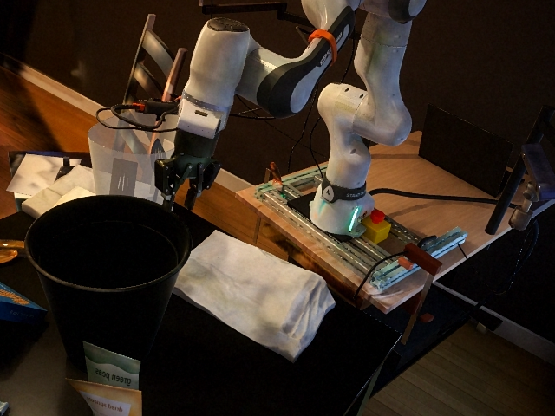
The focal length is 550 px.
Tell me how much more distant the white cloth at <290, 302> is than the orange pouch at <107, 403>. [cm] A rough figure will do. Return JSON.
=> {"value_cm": 42}
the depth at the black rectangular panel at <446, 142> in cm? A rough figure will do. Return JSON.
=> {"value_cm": 203}
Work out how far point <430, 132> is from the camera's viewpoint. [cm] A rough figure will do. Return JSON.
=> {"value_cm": 206}
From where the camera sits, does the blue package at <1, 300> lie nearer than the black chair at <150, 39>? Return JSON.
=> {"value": true}
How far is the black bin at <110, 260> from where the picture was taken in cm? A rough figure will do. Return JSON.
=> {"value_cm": 113}
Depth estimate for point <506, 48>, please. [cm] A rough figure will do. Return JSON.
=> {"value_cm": 207}
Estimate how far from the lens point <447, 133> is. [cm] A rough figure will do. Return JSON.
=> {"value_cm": 200}
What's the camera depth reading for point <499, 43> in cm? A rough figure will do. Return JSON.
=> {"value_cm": 207}
